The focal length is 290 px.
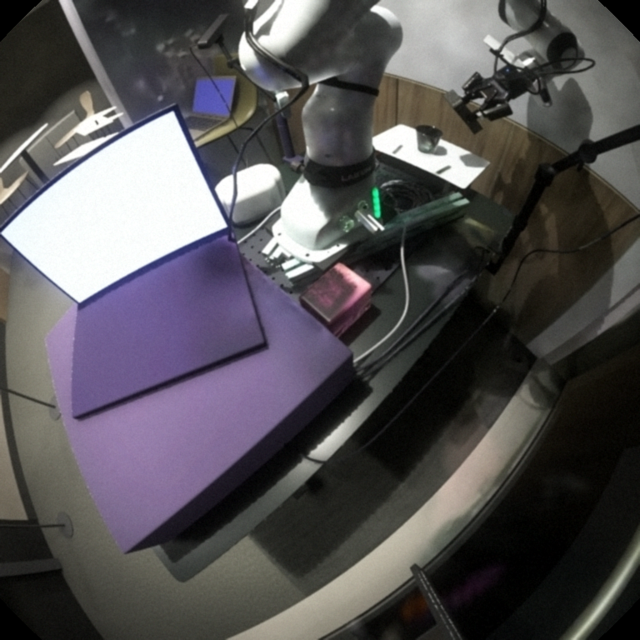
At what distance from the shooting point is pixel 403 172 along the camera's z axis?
2.198 feet

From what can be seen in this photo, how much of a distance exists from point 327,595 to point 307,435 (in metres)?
1.02

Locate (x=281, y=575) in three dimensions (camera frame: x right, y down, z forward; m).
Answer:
(-0.160, 1.054, 0.873)

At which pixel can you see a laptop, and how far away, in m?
[171,262], 0.441 m

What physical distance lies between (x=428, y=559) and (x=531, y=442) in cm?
66.3

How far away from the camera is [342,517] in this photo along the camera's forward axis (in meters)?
0.97

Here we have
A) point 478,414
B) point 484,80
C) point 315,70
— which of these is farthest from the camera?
point 478,414

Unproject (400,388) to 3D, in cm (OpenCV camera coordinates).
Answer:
(33.9, 29.0, 117.7)

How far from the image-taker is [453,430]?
106.7 cm

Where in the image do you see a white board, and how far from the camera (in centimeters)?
(402, 148), 65.4 centimeters

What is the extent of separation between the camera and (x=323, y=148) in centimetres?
38.6

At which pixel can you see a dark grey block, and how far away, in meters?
[451, 97], 0.450 meters

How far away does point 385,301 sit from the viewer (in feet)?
1.69

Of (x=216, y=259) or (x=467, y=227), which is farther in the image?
(x=467, y=227)

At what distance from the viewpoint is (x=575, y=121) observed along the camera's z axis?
0.42 metres

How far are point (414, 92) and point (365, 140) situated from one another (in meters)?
0.69

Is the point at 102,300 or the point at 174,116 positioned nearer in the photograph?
the point at 174,116

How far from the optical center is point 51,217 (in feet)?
0.94

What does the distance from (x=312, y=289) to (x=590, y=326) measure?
3.650 ft

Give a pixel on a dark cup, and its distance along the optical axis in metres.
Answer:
(426,141), 0.597 metres

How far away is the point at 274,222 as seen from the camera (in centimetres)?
55.6
